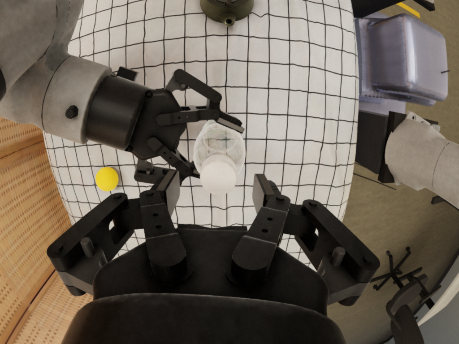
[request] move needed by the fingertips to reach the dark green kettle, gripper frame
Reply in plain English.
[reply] The arm brings its fingertips to the dark green kettle by translating the gripper 0.5 inches to the right, 7.6 inches up and 7.2 inches forward.
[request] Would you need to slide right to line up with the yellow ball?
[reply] Nope
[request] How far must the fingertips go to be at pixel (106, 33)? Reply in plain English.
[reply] Pixel (106, 33) lies roughly 15.1 inches from the fingertips.
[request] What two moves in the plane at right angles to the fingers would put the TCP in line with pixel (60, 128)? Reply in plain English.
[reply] For a straight-on approach to pixel (60, 128), shift the end effector 5.9 inches to the left and 2.0 inches up.
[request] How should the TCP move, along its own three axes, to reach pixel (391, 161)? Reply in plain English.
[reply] Measured from the fingertips in the end effector's frame, pixel (391, 161) lies 15.0 inches to the right, 1.7 inches down and 7.7 inches forward.
